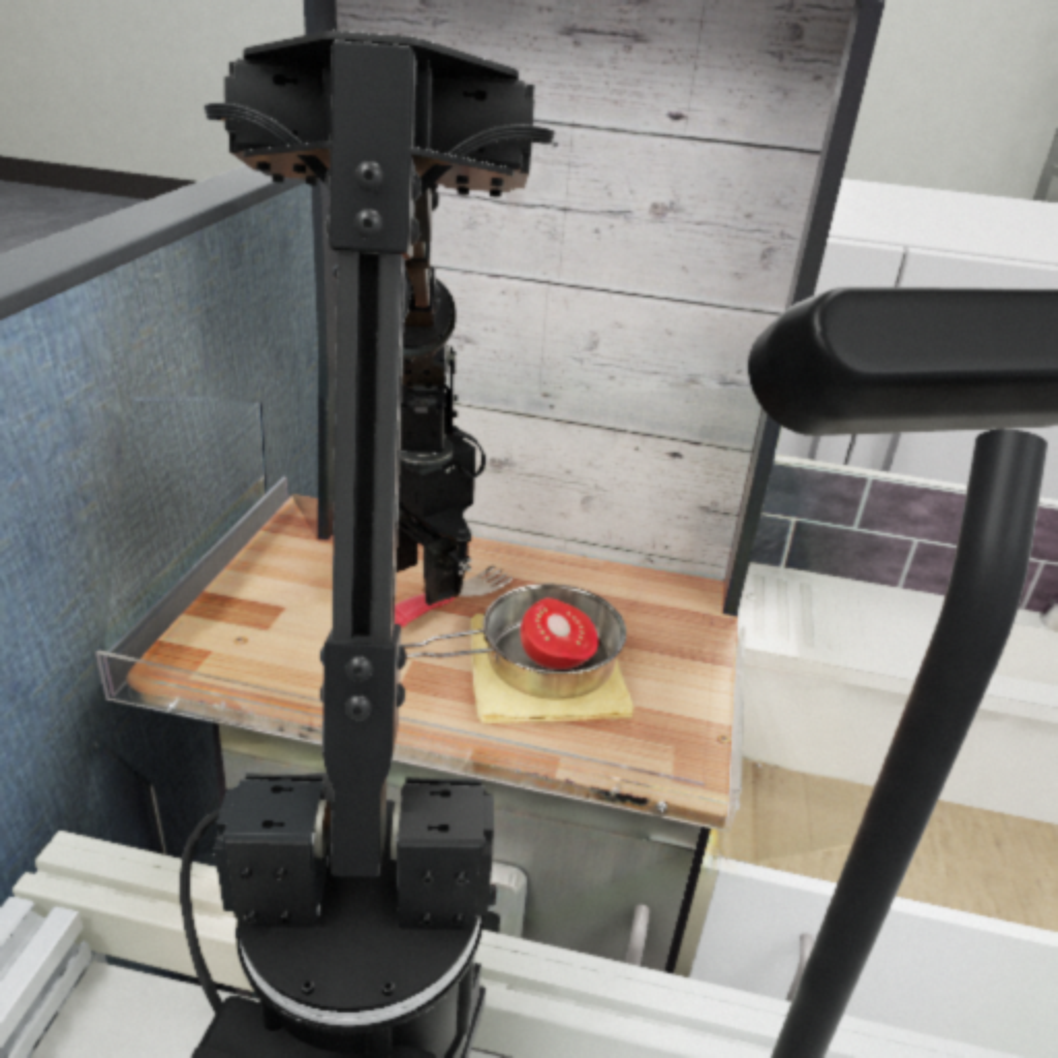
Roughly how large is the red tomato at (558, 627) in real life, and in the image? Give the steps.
Physical size ≈ 4.9 cm
Edge pixels: (558, 601), (558, 668)
Size in pixels = 668 - 601 = 67 px
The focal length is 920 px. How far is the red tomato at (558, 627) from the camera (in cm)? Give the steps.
Depth = focal length * physical size / size in pixels = 920 * 4.9 / 67 = 67.3 cm
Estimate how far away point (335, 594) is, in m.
0.311
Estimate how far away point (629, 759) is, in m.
0.585
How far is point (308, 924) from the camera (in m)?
0.343
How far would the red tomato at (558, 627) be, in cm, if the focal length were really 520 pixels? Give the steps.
Depth = focal length * physical size / size in pixels = 520 * 4.9 / 67 = 38.0 cm
